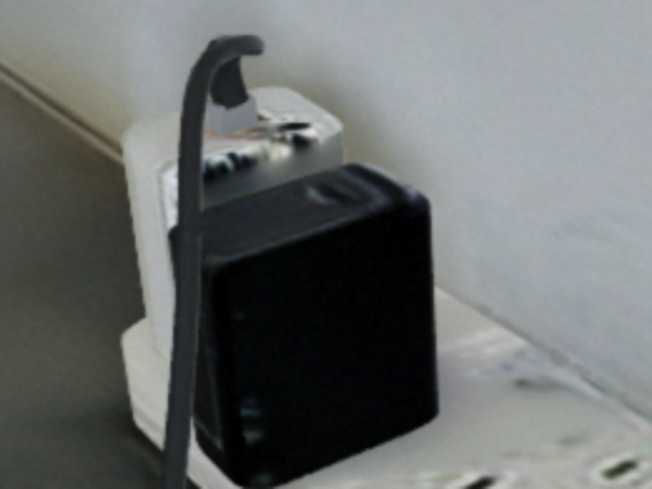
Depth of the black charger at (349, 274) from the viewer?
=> Estimated at 27.7 cm.
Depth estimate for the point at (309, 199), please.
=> Roughly 28.6 cm from the viewpoint.
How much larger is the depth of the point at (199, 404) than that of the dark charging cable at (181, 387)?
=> The point at (199, 404) is 6.1 cm farther back.
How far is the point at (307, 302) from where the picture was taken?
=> It's about 27.4 cm away.
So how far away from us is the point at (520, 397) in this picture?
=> Maybe 31.3 cm.
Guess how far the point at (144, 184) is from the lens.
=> It's about 31.2 cm away.
